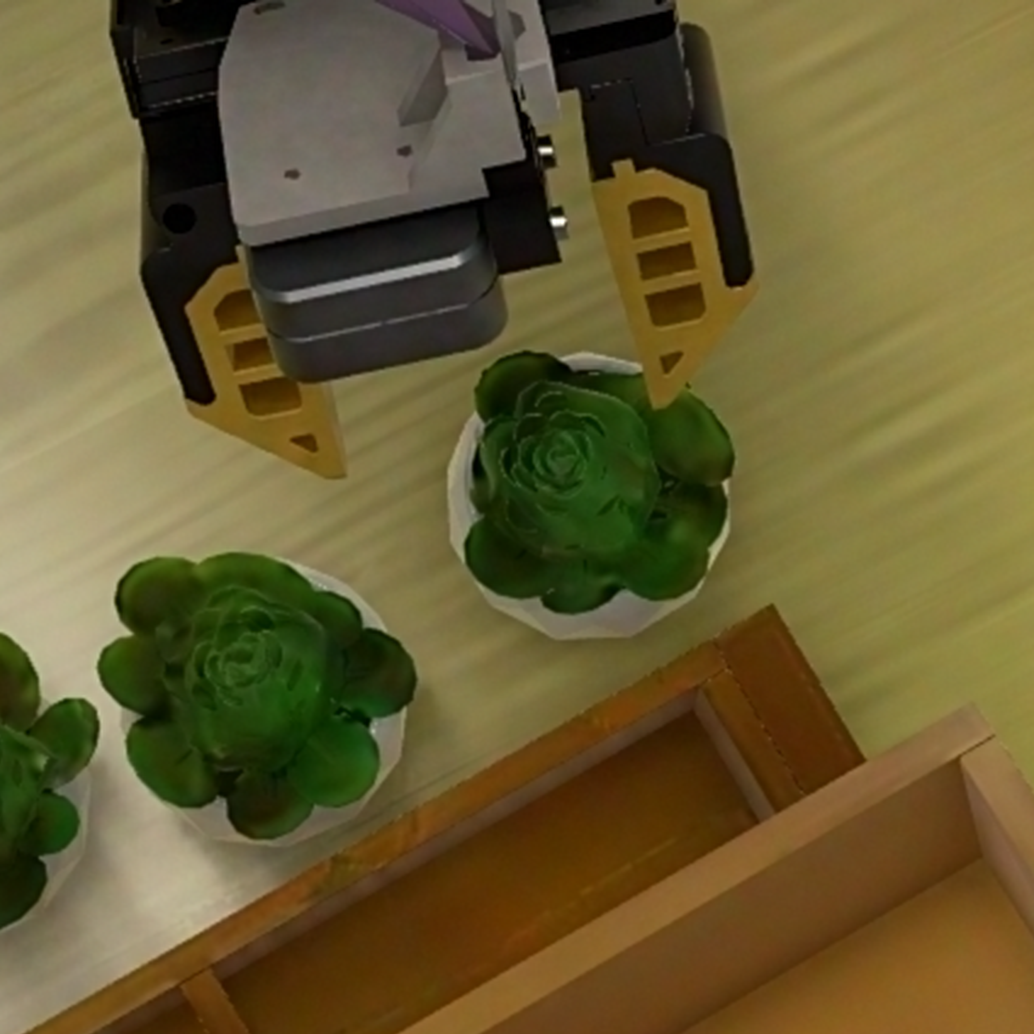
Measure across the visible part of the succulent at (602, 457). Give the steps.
True size ≈ 6.1 cm
Edges: (544, 632), (634, 362)
Size in pixels = √((634 - 544)² + (632 - 362)²) = 285 px
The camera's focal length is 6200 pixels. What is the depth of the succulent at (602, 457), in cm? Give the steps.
Distance = focal length × true size / size in pixels = 6200 × 6.1 / 285 = 132.7 cm
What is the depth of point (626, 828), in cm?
134.1
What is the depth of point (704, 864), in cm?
98.4
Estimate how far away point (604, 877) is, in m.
1.339
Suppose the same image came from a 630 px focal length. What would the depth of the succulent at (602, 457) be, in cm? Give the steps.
Distance = focal length × true size / size in pixels = 630 × 6.1 / 285 = 13.5 cm
